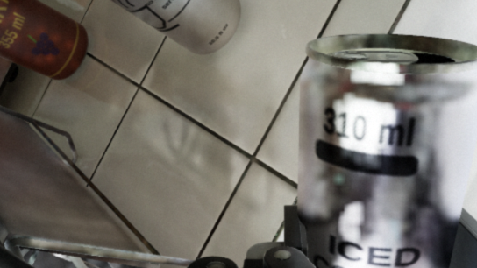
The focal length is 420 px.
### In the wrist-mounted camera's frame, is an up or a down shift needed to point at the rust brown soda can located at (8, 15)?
up

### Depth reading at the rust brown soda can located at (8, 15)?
approx. 36.8 centimeters

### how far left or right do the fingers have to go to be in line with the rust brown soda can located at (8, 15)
left by 27.3 centimeters

